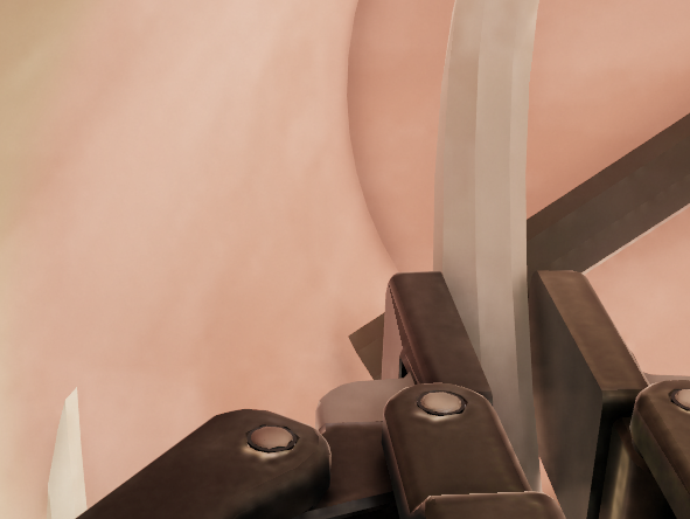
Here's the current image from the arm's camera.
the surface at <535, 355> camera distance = 16.6 cm
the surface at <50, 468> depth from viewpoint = 14.4 cm
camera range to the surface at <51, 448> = 14.5 cm
